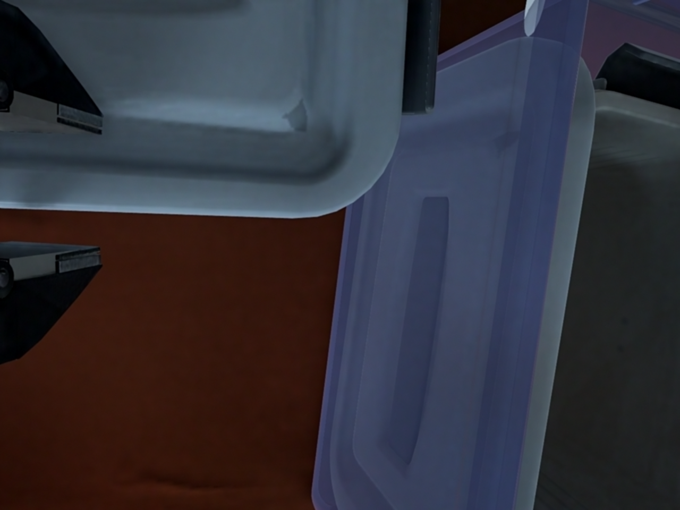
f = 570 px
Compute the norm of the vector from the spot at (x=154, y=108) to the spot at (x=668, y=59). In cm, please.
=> 21.4 centimeters
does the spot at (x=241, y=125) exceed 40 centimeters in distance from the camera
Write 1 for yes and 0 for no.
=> 0
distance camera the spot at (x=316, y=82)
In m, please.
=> 0.198 meters
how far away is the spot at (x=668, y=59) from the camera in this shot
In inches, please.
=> 9.6 inches
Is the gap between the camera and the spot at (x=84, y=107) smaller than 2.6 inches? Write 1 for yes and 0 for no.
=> 0
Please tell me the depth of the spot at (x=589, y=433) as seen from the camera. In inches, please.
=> 14.8 inches
